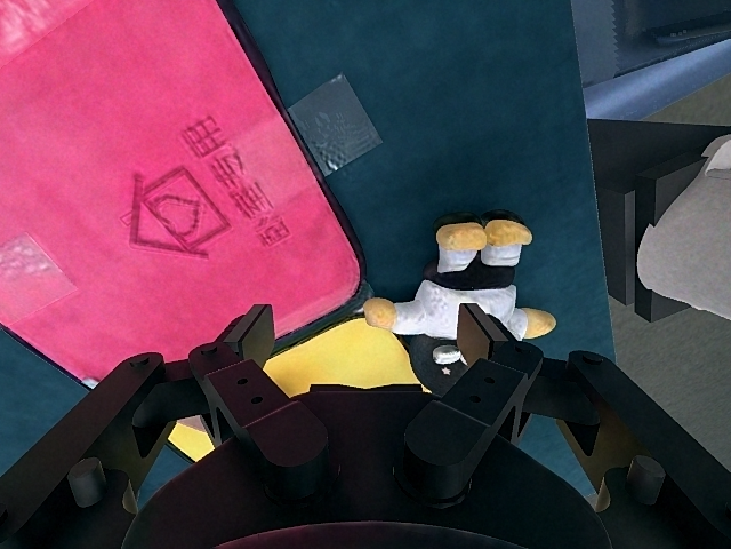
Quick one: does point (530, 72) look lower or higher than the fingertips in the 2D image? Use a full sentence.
Point (530, 72) is higher in the 2D image.
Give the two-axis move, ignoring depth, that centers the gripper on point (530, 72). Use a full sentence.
To point right at point (530, 72), I need to shift 12.3cm right and 13.7cm up.
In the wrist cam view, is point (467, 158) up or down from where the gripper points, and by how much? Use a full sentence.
The end-effector-frame vertical offset from the gripper line to point (467, 158) comes out to 7.6cm up.
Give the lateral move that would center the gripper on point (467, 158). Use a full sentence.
The left/right displacement of point (467, 158) relative to the tool tip is 8.4cm right.
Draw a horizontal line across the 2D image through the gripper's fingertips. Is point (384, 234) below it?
No.
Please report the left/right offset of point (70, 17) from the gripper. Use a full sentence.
The left-right offset of point (70, 17) with respect to the end effector is 17.5cm left.
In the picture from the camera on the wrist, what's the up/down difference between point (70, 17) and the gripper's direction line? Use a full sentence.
In the eye-in-hand camera, the up/down gap between the gripper's aim and point (70, 17) is 15.3cm up.
